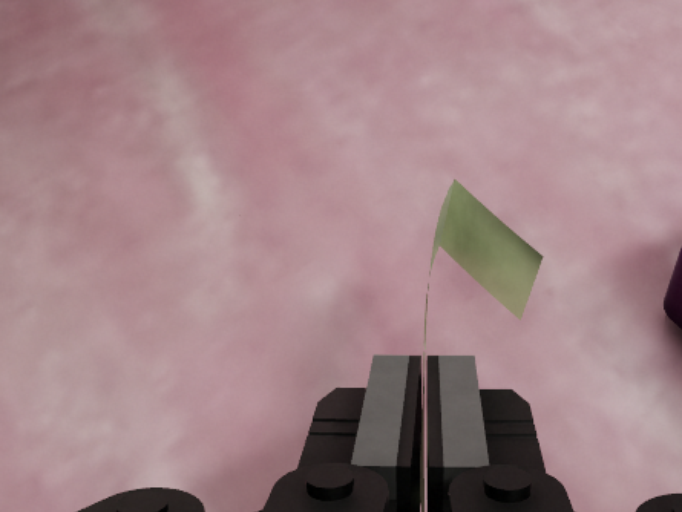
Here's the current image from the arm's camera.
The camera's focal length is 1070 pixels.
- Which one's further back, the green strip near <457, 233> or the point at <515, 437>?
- the green strip near <457, 233>
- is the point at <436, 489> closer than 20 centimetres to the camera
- yes
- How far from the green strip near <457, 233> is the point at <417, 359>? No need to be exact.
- 4 centimetres
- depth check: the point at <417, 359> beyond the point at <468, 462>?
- yes
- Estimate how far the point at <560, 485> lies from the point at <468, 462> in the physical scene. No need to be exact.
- 1 centimetre
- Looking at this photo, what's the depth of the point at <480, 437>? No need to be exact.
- 12 centimetres
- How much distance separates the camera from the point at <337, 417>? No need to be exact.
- 14 centimetres
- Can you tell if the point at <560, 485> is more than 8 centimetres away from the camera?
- yes
